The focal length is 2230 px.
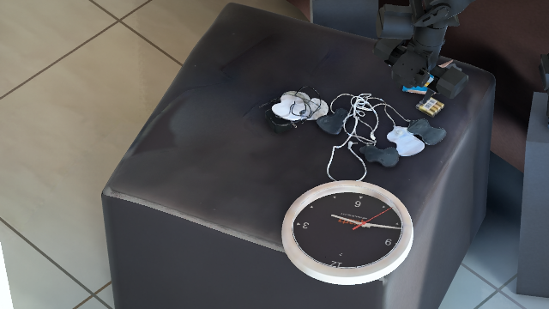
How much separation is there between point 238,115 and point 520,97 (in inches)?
24.63

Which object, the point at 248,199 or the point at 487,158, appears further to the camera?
the point at 487,158

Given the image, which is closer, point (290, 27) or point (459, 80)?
point (459, 80)

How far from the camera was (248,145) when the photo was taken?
4.405 meters

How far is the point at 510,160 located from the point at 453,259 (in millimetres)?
313

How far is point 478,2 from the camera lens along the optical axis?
4.770 meters

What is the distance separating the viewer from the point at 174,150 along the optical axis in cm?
440.3

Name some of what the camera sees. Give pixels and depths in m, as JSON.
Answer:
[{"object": "wall clock", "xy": [365, 218], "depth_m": 4.204}, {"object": "black electrical accessory", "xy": [276, 126], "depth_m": 4.408}]

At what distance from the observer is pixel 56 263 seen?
483.4 cm

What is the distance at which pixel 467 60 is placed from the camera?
4.758 metres

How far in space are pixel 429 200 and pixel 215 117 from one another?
1.547 ft

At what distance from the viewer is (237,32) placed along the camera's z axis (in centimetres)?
463.5

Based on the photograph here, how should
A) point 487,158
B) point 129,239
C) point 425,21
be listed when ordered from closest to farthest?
point 425,21
point 129,239
point 487,158

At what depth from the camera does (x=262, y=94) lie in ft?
14.773

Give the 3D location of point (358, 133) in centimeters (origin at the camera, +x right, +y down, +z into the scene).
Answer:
(16.8, -4.2, 441.8)

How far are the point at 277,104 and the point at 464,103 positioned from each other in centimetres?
37.9

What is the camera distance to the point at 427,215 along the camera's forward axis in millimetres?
4353

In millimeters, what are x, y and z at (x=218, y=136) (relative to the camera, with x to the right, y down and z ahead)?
(-112, -37, 4426)
